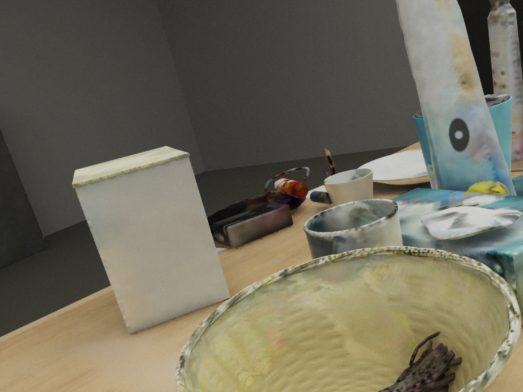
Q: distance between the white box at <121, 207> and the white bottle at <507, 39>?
603mm
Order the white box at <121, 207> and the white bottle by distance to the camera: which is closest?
the white box
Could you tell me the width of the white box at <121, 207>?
108mm
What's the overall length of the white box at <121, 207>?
184mm
